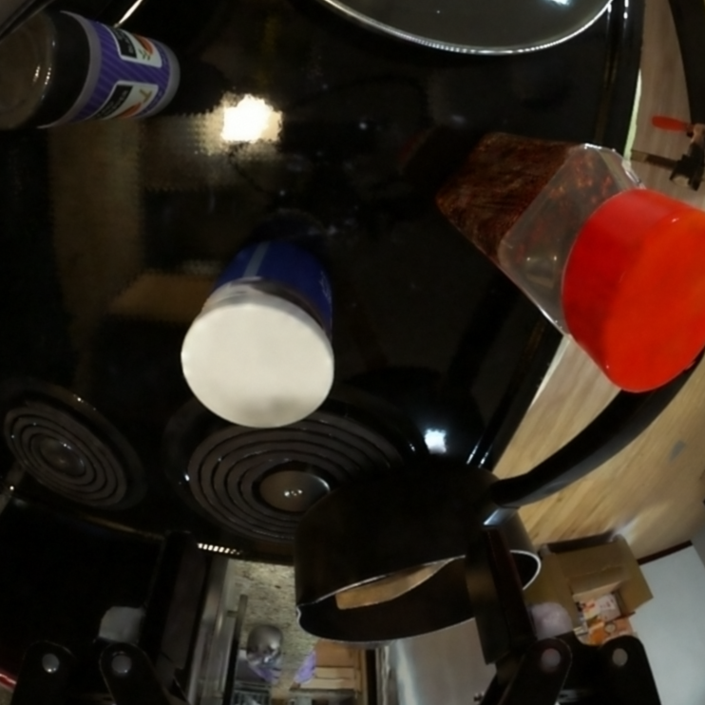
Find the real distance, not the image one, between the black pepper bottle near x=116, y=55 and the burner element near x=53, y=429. 322 mm
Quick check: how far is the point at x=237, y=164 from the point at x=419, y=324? 146 mm
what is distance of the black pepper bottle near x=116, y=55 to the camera 96 mm
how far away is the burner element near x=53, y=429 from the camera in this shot 283 mm
